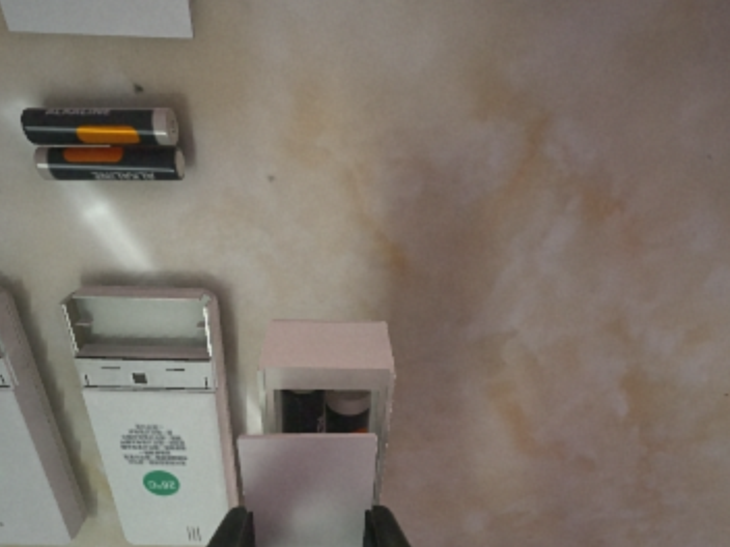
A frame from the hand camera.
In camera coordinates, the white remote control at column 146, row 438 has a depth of 0.171 m.
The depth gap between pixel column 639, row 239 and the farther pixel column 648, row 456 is 0.044 m.
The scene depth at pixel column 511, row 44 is 0.143 m.
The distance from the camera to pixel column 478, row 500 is 0.221 m.
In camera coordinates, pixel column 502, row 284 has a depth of 0.174 m.
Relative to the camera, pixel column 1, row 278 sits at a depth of 0.159 m.
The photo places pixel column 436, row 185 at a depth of 0.158 m.
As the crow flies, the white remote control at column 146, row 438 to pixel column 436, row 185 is 0.149 m.
